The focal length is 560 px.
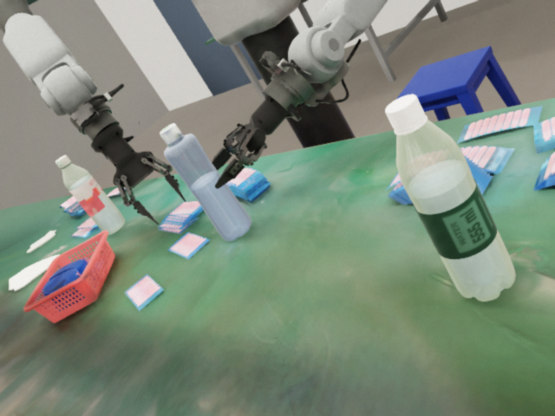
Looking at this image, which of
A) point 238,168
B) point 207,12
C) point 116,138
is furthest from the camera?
point 207,12

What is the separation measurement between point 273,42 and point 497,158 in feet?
2.194

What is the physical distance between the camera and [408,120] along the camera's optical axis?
1.617ft

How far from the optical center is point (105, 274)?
1.199 metres

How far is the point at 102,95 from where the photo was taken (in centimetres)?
104.6

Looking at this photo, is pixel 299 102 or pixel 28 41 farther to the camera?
pixel 28 41

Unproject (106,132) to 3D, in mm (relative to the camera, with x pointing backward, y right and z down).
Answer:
(-1057, -324, -143)

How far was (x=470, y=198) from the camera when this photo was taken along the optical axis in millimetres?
517

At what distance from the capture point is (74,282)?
1086mm

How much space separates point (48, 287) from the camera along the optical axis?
3.771ft

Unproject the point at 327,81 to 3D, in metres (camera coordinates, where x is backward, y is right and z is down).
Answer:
(-0.980, 0.087, -0.223)

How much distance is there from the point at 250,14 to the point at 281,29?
0.296ft

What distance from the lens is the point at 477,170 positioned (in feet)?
2.433

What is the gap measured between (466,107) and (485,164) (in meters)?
1.200

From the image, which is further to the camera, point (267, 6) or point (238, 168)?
point (267, 6)

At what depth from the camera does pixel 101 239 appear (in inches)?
48.34

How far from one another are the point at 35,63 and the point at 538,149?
920 mm
